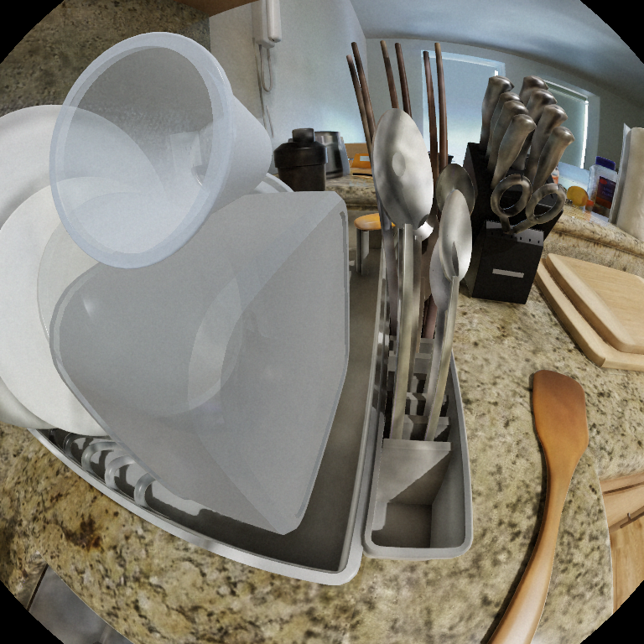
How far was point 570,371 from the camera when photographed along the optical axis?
24.4 cm

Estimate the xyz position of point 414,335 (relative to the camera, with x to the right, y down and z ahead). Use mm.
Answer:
(52, 8, 153)

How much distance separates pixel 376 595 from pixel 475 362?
245 millimetres

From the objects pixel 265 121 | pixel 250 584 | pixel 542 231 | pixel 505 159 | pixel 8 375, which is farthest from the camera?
pixel 265 121

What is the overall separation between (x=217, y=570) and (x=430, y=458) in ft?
0.531

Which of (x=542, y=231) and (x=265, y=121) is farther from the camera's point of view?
(x=265, y=121)

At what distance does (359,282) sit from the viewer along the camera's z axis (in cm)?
39.1

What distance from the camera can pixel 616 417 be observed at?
0.589 feet

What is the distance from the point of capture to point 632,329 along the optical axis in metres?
0.235

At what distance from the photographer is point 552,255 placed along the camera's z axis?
43.2 cm

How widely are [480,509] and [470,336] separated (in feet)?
0.683

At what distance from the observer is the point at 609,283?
0.342 m

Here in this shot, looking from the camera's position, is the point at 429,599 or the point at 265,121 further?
the point at 265,121

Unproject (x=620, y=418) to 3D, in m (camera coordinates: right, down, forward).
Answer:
(0.331, 0.108, 0.176)

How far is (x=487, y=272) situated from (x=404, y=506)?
331mm

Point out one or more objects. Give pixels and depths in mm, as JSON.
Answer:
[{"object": "brown wooden spatula", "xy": [553, 407], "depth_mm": 208}, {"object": "translucent plastic container", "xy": [256, 400], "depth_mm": 79}, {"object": "wooden cutting board", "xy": [618, 307], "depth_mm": 280}, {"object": "frosted plastic cup", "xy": [134, 204], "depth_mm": 97}, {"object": "utensils", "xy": [418, 185], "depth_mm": 119}, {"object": "spoon", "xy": [450, 217], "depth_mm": 113}]

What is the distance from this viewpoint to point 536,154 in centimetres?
22.7

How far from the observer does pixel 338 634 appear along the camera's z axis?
9.7 centimetres
